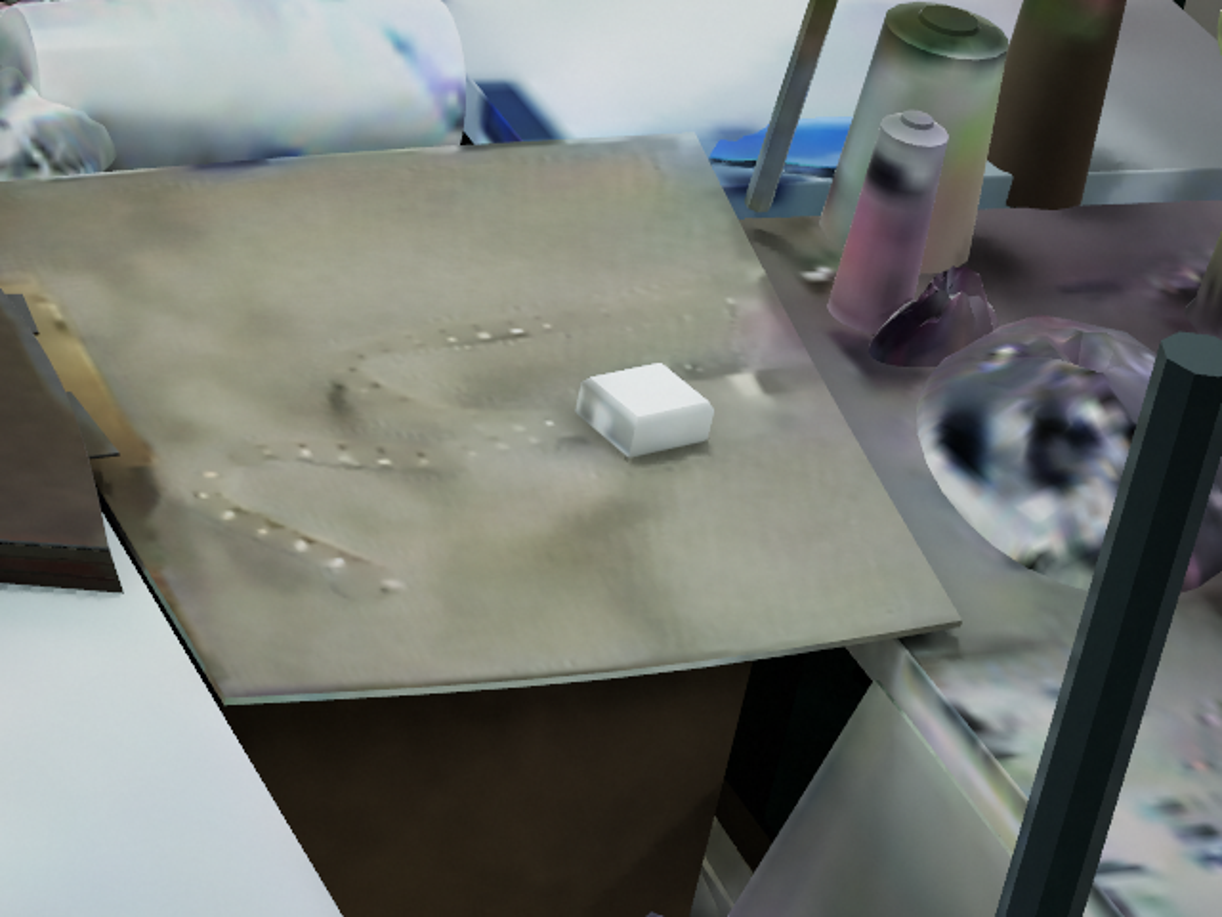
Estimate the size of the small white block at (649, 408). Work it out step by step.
Real span ≈ 6.2 cm
Edges: (588, 422), (704, 397)
Span in the image = √((704 - 588)² + (422 - 397)²) = 119 px
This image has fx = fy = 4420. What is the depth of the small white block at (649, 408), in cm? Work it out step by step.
Depth = focal length × real span / span in the image = 4420 × 6.2 / 119 = 230.3 cm
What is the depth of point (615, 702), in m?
2.19
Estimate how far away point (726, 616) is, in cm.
218.7
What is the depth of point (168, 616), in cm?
213.1
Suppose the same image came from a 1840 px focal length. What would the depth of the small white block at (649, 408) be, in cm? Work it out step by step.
Depth = focal length × real span / span in the image = 1840 × 6.2 / 119 = 95.9 cm
